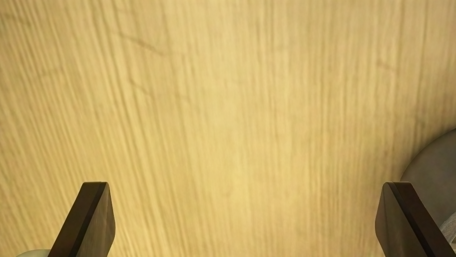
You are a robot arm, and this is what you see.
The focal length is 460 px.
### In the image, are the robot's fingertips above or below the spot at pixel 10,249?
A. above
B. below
A.

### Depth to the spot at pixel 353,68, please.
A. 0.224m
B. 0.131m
A.

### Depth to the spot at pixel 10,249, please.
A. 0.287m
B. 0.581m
A.

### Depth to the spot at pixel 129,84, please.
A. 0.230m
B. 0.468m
A.

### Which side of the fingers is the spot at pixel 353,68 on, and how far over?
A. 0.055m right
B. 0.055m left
A.

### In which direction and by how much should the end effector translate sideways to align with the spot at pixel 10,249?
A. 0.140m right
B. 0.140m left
B.

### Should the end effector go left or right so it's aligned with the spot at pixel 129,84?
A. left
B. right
A.

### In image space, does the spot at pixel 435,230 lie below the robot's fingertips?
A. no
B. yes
B.

